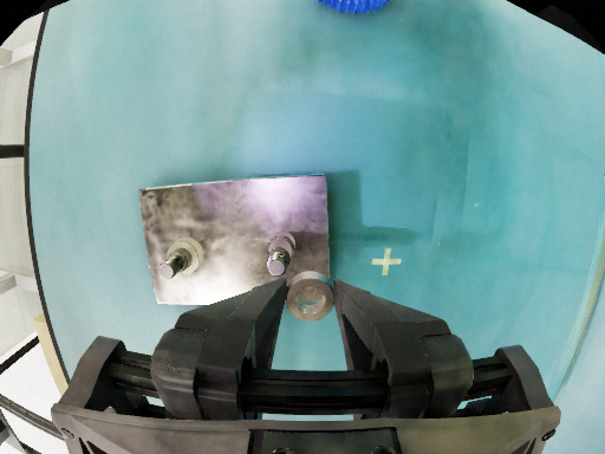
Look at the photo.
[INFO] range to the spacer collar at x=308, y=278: 15.0 centimetres
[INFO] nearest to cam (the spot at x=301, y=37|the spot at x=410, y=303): the spot at x=301, y=37
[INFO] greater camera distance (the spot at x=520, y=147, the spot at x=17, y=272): the spot at x=17, y=272
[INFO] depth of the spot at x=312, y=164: 24.0 centimetres
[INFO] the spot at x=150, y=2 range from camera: 20.6 centimetres
